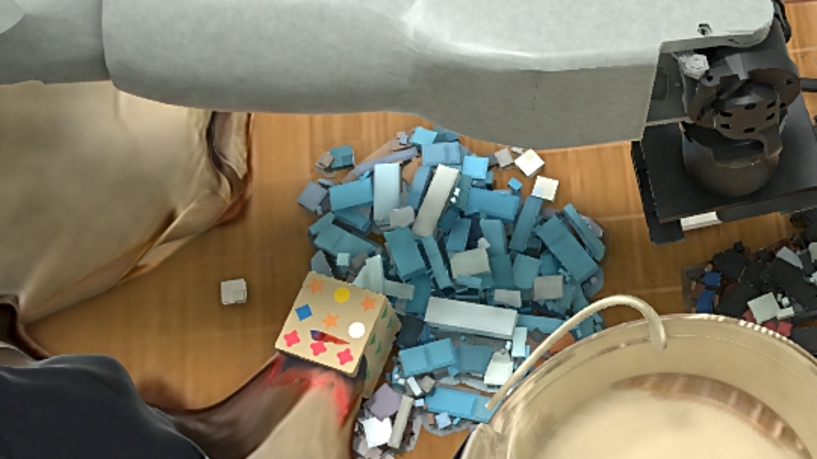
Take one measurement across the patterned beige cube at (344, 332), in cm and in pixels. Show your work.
Physical size: about 7.2 cm
Endpoints: (292, 308), (388, 352)
Size in the image = sqrt((388 - 292)^2 + (352 - 308)^2) = 106 px
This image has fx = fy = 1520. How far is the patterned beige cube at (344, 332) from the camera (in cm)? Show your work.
Distance from the camera = focal length * physical size / size in the image = 1520 * 7.2 / 106 = 103.2 cm
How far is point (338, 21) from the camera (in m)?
0.747
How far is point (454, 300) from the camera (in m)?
1.003
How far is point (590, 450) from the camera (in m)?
0.974
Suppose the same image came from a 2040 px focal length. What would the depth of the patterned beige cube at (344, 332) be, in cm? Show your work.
Distance from the camera = focal length * physical size / size in the image = 2040 * 7.2 / 106 = 138.6 cm
